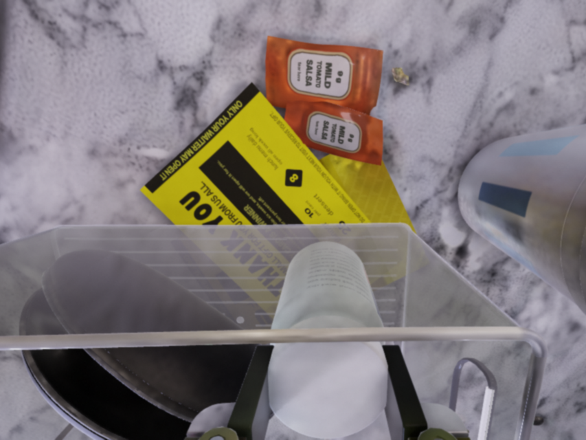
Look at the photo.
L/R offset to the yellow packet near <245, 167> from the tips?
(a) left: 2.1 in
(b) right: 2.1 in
(a)
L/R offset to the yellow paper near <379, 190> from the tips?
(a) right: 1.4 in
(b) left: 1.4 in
(a)
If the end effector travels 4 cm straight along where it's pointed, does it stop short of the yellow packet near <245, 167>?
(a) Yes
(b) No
(a)
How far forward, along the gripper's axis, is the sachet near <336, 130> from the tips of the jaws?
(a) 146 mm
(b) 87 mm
(b)
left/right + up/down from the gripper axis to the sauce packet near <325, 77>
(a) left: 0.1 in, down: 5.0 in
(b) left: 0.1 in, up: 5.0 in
(b)
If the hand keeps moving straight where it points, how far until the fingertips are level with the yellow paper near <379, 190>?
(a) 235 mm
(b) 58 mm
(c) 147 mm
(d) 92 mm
(d)
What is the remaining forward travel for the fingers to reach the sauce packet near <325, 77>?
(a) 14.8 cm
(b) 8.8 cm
(b)
